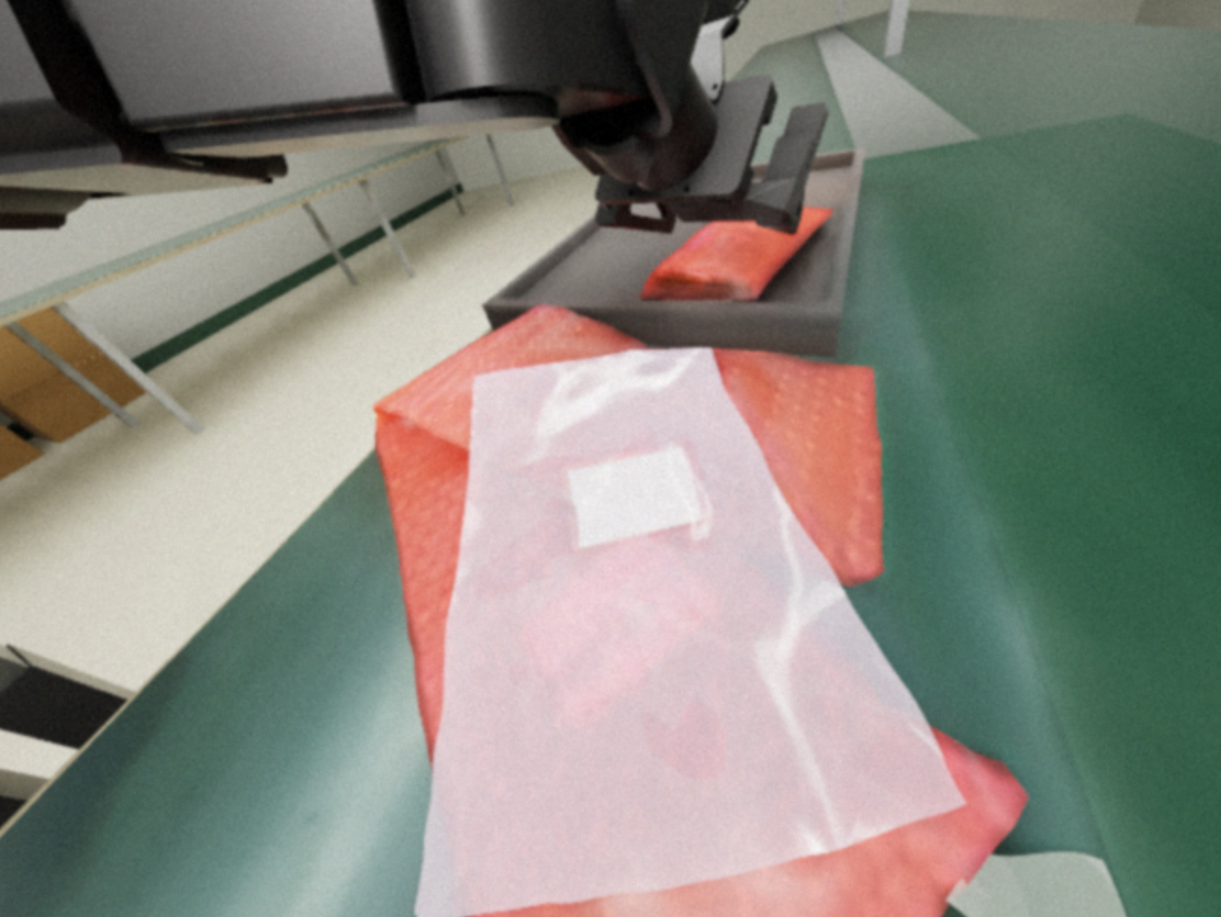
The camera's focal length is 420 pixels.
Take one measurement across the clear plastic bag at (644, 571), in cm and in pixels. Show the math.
Real size ≈ 23.6 cm
Opposite edges: (610, 355), (694, 883)
Size in pixels = √((694 − 610)² + (883 − 355)²) = 535 px
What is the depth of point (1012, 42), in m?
0.929
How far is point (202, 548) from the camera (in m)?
1.450
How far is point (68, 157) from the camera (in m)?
0.150
